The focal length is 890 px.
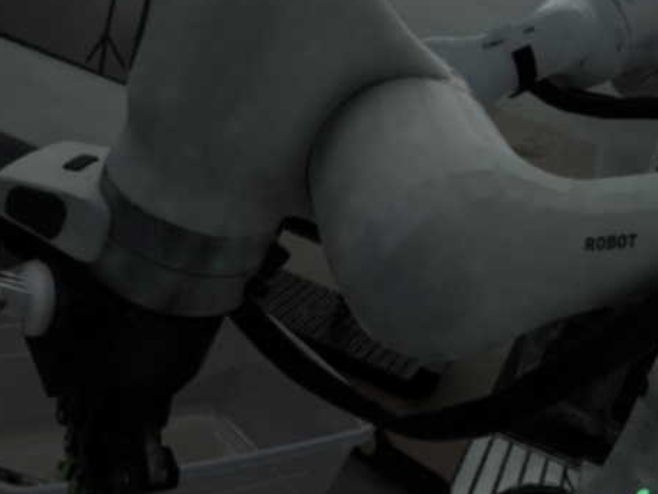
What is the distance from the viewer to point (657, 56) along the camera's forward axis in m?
0.98

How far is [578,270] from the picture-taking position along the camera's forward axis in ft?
1.17

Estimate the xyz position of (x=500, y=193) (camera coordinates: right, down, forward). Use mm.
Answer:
(65, -20, 335)

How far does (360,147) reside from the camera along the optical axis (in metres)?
0.37

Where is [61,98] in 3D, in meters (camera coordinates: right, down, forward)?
(-0.553, -0.309, 1.923)

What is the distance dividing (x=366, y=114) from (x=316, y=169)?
0.04 metres

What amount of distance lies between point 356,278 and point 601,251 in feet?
0.33

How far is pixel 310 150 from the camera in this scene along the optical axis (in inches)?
16.69

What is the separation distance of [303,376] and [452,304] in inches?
8.59

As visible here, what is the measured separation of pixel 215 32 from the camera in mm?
368

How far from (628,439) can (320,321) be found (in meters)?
0.45

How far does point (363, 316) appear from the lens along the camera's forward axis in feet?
1.17

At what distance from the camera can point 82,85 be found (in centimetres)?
207.2

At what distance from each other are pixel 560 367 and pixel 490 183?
99mm

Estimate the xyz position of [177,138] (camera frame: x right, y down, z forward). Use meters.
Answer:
(-0.064, -0.046, 0.389)

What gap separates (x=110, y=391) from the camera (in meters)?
0.49

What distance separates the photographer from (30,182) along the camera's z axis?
1.418ft
